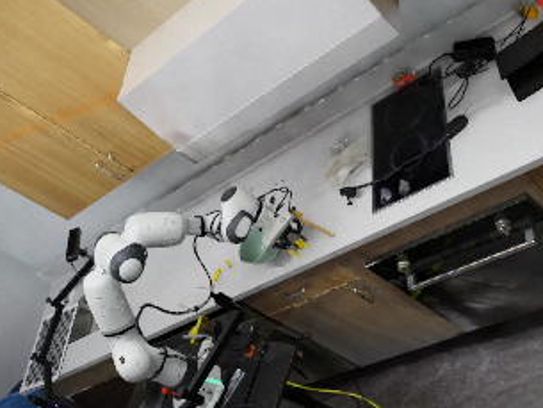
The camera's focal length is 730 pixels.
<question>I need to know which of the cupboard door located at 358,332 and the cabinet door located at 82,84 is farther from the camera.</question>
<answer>cupboard door</answer>
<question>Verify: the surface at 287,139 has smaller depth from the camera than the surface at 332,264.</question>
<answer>No.</answer>
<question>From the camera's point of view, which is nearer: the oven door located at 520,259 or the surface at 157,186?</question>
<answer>oven door located at 520,259</answer>
